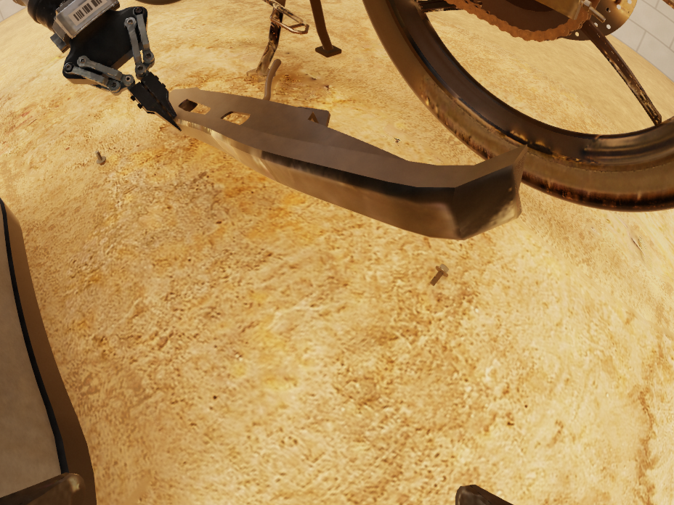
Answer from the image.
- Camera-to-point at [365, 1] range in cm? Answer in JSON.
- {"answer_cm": 41.3}
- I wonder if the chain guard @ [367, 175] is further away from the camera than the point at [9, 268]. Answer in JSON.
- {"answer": false}
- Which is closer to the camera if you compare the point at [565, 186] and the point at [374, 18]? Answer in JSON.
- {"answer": "point at [565, 186]"}
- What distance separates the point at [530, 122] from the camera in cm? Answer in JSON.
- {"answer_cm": 37.3}
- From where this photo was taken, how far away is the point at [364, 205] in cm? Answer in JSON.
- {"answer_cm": 11.5}
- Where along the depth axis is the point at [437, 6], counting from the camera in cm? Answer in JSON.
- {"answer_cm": 37.2}
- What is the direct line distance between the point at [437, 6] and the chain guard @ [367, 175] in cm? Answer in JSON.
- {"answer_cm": 42.5}
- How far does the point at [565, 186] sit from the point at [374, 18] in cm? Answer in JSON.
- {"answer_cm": 34.1}
